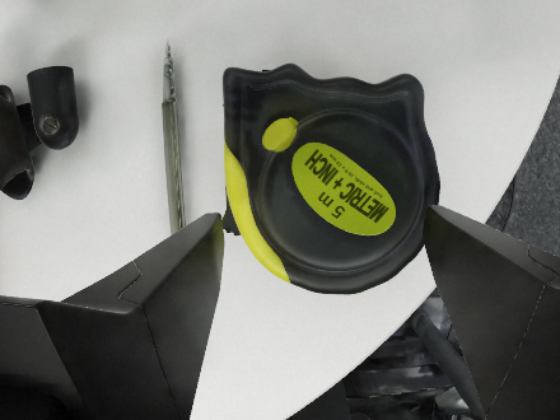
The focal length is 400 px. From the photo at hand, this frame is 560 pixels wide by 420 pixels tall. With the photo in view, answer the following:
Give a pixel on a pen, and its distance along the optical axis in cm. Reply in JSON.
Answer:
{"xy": [172, 126], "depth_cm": 16.3}

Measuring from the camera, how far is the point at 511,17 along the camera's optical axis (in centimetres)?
15.9

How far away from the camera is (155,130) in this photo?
171 mm

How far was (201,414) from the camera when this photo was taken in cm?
19.3

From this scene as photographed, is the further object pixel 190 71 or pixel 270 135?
pixel 190 71

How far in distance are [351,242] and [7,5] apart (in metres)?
0.21

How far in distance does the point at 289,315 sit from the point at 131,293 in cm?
12.8

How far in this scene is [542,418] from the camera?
55 mm

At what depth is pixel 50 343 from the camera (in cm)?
3.7

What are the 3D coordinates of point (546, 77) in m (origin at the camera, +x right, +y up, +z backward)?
(0.132, 0.064, -0.162)

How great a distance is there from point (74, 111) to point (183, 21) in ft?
0.21

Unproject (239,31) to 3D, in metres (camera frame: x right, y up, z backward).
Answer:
(-0.017, 0.078, -0.164)

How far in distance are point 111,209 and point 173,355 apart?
0.408 feet

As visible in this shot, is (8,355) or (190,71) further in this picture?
(190,71)

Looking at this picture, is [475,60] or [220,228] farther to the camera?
[475,60]

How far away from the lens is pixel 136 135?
0.17m

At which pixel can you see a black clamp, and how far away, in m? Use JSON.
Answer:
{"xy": [5, 130], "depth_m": 0.143}

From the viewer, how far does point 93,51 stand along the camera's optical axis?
0.17 m

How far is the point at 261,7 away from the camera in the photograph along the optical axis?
16.2 cm
